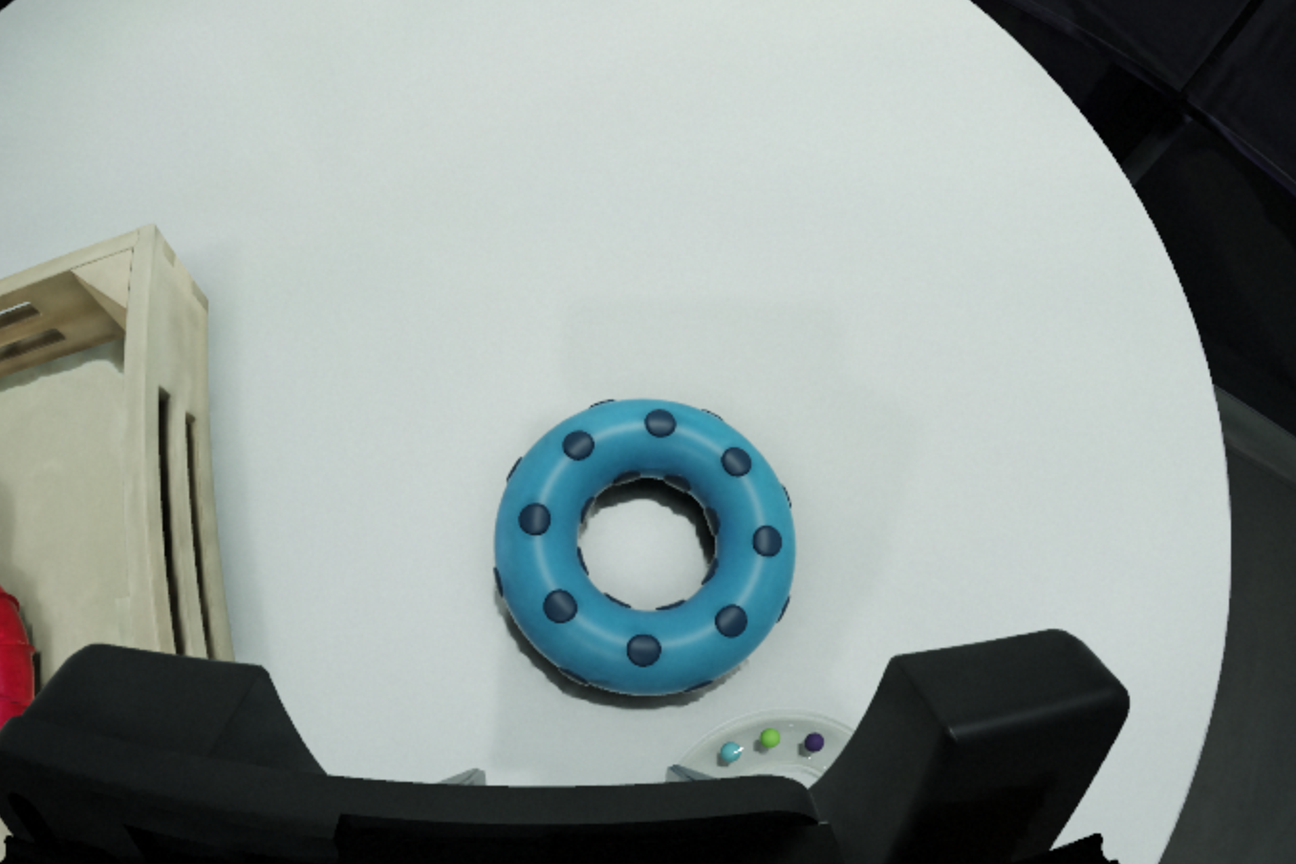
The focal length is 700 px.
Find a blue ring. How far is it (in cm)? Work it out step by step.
Position in the image: (723, 480)
Edge pixels: (538, 439), (752, 653)
Span in pixels = √((752 − 538)² + (653 − 439)²) = 303 px
True span ≈ 9.4 cm
Depth = focal length × true span / span in pixels = 700 × 9.4 / 303 = 21.7 cm
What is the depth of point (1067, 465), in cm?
25.4
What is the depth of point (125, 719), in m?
0.039
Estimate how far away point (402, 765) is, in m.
0.198
